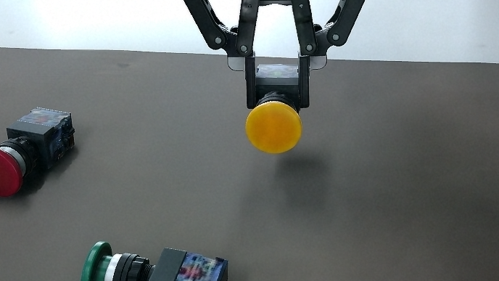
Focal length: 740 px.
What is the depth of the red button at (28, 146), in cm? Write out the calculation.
Physical span: about 4.1 cm
Edges: (12, 123), (45, 168)
Apparent span = sqrt((45 - 12)^2 + (168 - 123)^2) = 56 px
Depth = focal length * physical span / apparent span = 740 * 4.1 / 56 = 54.2 cm
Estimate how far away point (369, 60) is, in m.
0.71
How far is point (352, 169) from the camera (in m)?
0.55
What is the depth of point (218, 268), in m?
0.42
